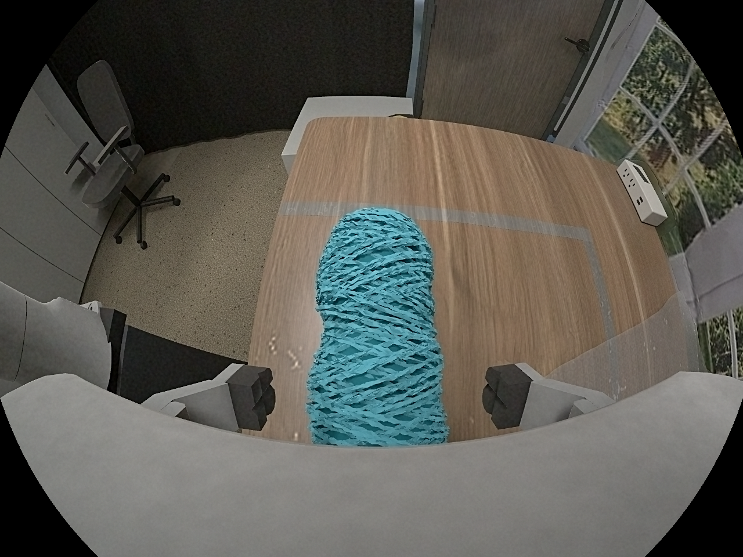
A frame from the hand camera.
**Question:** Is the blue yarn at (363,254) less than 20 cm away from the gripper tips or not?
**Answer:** Yep

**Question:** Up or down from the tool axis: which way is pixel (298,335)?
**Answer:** Go down.

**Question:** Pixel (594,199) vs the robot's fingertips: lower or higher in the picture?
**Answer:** Pixel (594,199) is higher in the picture.

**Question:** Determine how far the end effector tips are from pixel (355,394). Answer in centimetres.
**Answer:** 7.9 cm.

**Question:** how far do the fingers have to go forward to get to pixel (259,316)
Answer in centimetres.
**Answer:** About 18.8 cm along the axis.

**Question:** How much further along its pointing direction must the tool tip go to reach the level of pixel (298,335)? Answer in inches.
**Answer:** Around 7.0 in to go.

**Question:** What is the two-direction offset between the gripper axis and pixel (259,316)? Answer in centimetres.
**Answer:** Move 13.0 cm left and 2.7 cm down.

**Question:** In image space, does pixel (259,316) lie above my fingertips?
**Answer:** Yep.

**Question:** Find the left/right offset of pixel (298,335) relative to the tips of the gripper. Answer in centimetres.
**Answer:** 8.2 cm left, approximately.

